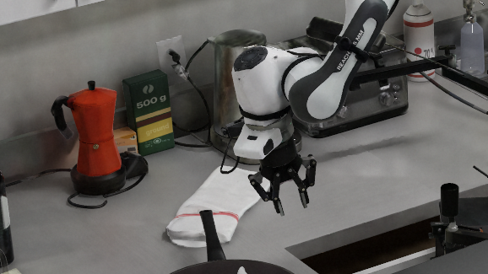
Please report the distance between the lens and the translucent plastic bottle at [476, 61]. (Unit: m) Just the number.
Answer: 4.83
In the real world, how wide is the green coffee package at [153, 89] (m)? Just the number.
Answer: 0.10
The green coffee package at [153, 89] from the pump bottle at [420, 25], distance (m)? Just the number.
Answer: 0.71
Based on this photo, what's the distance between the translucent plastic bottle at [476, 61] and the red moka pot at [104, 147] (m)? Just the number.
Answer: 1.03
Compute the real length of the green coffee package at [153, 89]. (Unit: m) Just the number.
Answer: 0.19
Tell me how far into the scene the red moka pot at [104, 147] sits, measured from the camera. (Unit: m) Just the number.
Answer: 4.35
